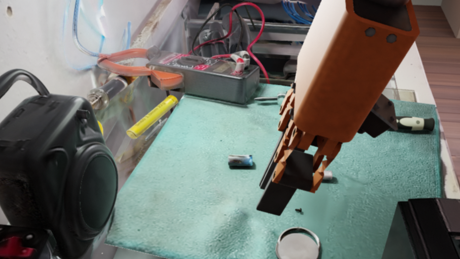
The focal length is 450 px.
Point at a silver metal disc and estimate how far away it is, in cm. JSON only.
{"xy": [291, 252], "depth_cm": 41.2}
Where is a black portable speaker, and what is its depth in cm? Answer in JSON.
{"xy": [32, 162], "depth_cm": 33.5}
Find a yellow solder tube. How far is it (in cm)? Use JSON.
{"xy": [166, 107], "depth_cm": 58.6}
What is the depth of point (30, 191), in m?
0.341
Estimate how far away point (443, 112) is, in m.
2.020
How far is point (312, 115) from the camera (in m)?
0.269
